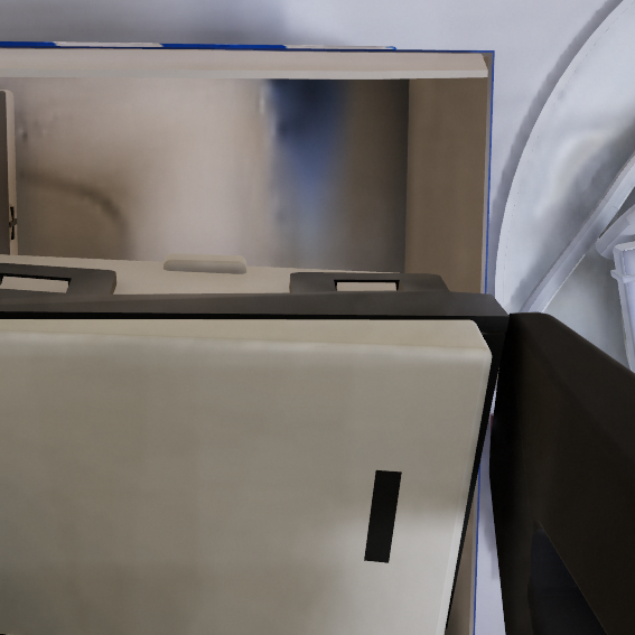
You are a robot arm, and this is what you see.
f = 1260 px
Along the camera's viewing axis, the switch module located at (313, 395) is 7 centimetres out.
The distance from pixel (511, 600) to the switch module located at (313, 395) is 2 centimetres.
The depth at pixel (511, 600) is 8 centimetres.
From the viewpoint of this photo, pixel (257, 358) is 7 centimetres away.
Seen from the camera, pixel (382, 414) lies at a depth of 7 centimetres.
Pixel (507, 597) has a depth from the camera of 9 centimetres.
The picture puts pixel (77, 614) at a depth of 8 centimetres.
